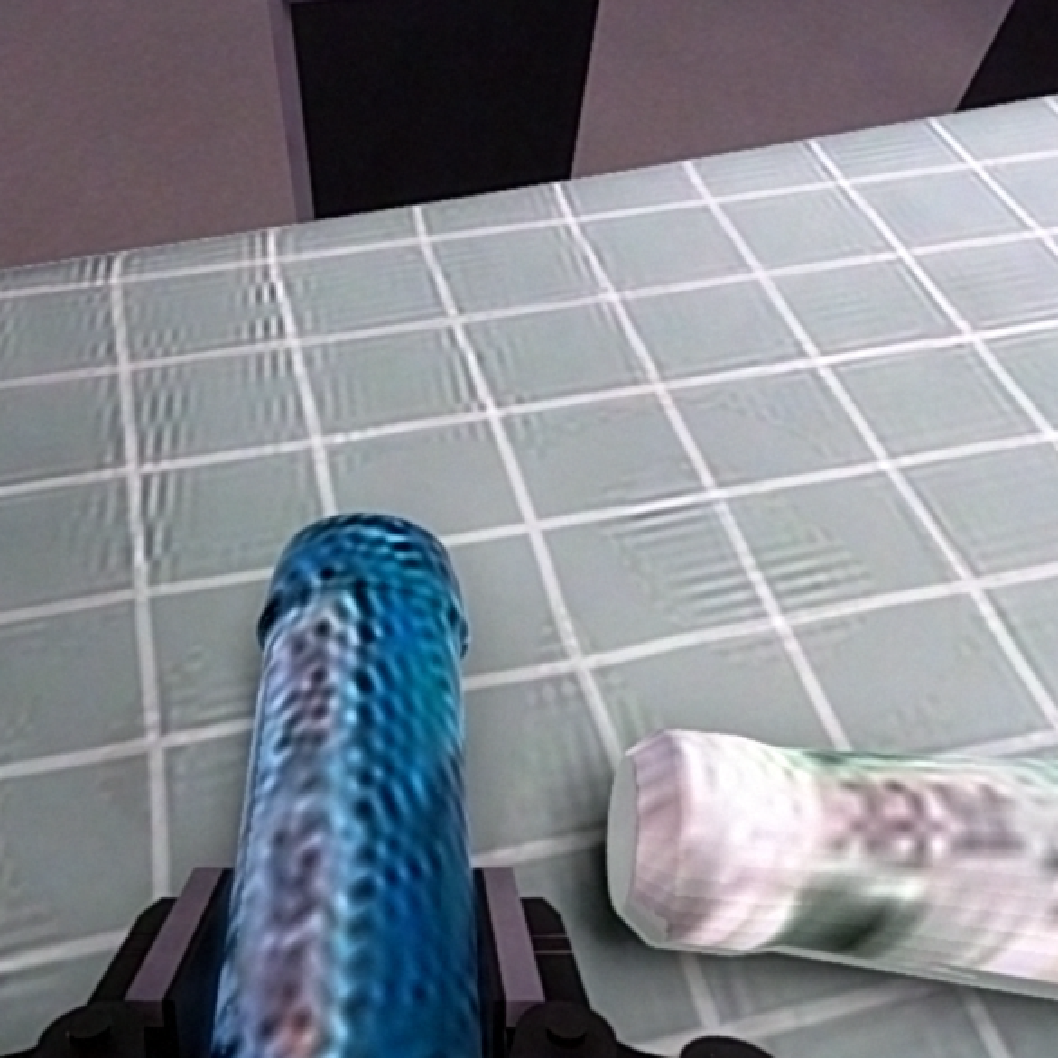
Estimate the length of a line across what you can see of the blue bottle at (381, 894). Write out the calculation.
Physical size ≈ 3.8 cm
Endpoints: (231, 899), (472, 891)
Size in the image = √((472 - 231)² + (899 - 891)²) = 241 px
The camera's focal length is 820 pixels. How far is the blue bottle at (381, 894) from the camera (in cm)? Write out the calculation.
Depth = focal length · physical size / size in the image = 820 · 3.8 / 241 = 12.9 cm
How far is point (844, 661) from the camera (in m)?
0.187
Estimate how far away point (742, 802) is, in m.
0.130
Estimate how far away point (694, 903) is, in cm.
12.9
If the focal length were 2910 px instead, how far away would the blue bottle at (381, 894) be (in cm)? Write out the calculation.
Depth = focal length · physical size / size in the image = 2910 · 3.8 / 241 = 45.9 cm
